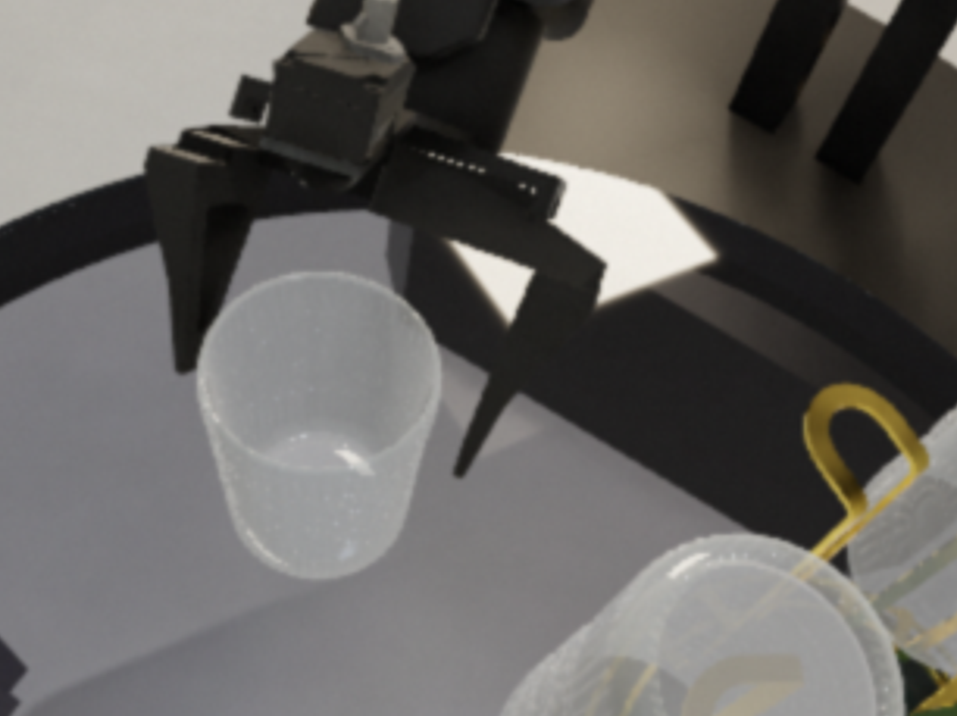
I'm curious how wide the clear glass at pixel (289, 401) is. Use cm. Round it. Number only. -> 7
